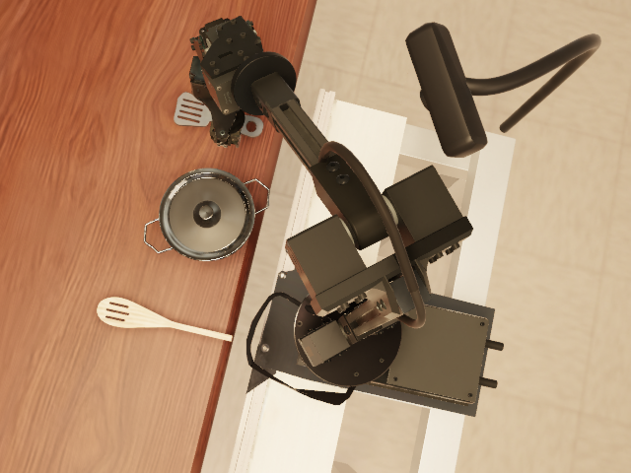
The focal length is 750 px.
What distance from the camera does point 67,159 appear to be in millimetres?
818

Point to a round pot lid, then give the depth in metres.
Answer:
(202, 206), 0.770 metres

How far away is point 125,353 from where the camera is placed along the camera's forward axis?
789 millimetres

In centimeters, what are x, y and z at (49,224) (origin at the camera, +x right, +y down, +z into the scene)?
(-28.4, -1.3, 80.4)

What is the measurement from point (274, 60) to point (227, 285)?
31.6 cm

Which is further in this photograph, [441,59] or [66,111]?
[66,111]

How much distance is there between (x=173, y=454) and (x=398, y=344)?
260 millimetres

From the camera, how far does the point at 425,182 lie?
1.498ft

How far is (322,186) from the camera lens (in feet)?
1.561

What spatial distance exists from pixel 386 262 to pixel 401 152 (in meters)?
0.496

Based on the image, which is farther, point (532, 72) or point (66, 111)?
point (66, 111)

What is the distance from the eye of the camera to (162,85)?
842mm

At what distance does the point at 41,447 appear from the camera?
0.765 meters

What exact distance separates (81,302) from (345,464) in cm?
85.6

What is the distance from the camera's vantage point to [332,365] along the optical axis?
72.7 cm

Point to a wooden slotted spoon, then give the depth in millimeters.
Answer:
(133, 320), 791 millimeters

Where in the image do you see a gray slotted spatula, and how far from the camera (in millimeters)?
(184, 122), 834 millimeters

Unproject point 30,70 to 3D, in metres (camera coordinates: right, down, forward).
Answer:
(-0.315, -0.183, 0.831)

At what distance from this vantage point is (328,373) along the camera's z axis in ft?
2.381
